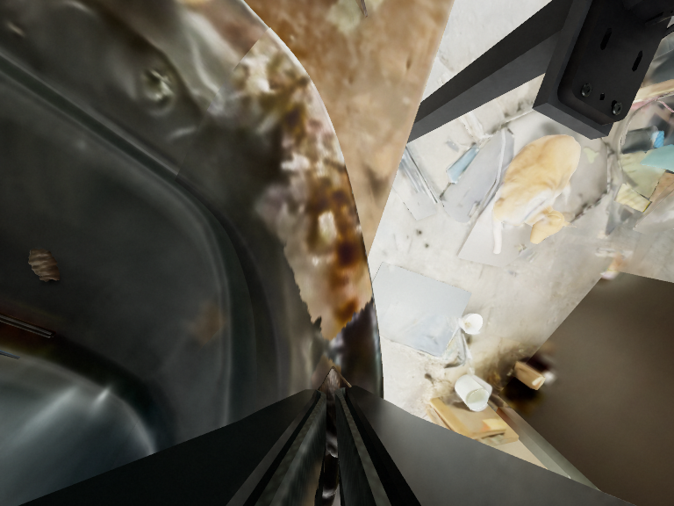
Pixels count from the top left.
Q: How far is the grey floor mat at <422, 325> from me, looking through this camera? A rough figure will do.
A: Around 123cm.
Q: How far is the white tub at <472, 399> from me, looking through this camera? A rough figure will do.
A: Around 136cm.
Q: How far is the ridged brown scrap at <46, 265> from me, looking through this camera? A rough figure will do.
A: Around 9cm.
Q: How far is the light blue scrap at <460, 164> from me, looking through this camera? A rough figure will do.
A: Around 106cm.
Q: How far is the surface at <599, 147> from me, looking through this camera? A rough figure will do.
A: Around 119cm.
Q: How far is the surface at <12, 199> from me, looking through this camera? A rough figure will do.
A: Around 9cm.
